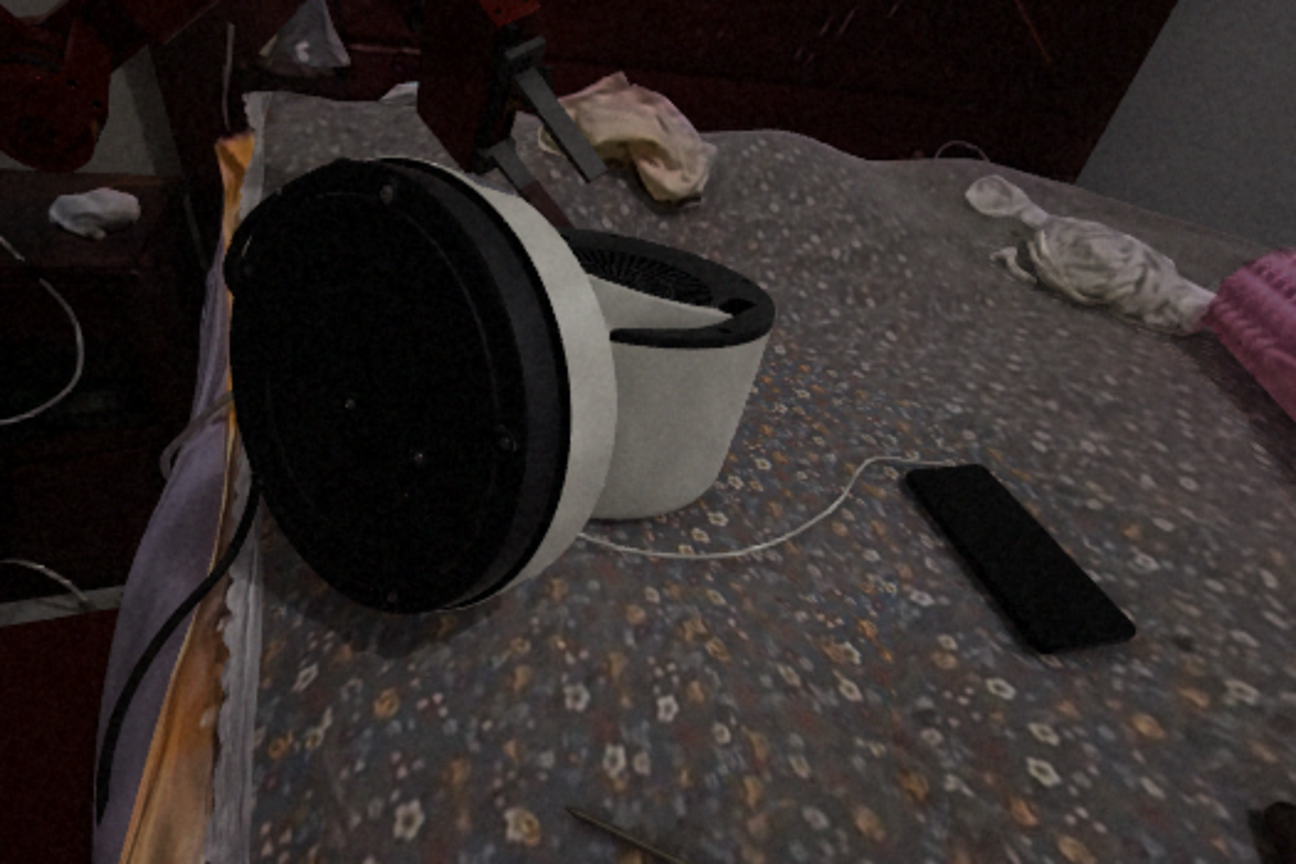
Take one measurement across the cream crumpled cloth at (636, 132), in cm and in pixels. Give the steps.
Physical size ≈ 17.6 cm
Edge pixels: (590, 86), (700, 197)
Apparent size = √((700 - 590)² + (197 - 86)²) = 156 px
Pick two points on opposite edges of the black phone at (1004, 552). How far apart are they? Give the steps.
Physical size ≈ 15.3 cm
Edge pixels: (926, 469), (1093, 646)
Apparent size = √((1093 - 926)² + (646 - 469)²) = 243 px
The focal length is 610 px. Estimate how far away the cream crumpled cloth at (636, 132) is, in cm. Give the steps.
Depth = focal length · physical size / apparent size = 610 · 17.6 / 156 = 68.8 cm
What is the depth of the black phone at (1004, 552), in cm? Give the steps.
Depth = focal length · physical size / apparent size = 610 · 15.3 / 243 = 38.4 cm
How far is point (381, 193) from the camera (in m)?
0.218
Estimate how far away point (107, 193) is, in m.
0.726
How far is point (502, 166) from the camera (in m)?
0.539
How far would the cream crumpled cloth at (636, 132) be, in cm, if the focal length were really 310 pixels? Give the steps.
Depth = focal length · physical size / apparent size = 310 · 17.6 / 156 = 35.0 cm
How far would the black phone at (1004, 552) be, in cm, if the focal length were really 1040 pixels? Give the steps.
Depth = focal length · physical size / apparent size = 1040 · 15.3 / 243 = 65.5 cm
